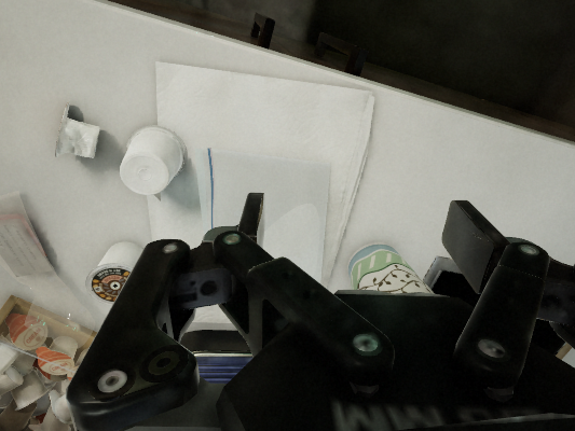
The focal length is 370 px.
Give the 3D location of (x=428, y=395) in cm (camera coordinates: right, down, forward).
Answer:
(2.8, 3.6, 7.4)

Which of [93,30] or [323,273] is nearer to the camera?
[93,30]

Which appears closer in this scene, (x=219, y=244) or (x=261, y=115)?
(x=219, y=244)

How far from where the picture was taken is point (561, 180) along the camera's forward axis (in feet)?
1.317

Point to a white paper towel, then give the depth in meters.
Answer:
[236,121], 0.321 meters

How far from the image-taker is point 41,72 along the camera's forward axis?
285 millimetres

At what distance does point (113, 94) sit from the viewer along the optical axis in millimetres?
300

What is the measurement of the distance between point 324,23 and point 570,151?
0.876 m

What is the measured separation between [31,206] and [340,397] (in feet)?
1.186

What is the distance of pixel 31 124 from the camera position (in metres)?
0.303

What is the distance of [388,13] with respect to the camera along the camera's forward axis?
109.7cm

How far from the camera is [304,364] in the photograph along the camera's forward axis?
0.262 feet

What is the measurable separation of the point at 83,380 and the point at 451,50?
4.419 feet

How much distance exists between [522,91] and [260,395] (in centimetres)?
150.8

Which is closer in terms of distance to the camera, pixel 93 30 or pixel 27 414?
pixel 93 30

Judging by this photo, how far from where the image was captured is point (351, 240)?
15.90 inches

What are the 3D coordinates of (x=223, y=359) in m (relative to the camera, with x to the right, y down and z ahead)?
(-0.070, 0.158, 0.410)

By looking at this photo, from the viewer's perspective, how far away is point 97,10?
271mm
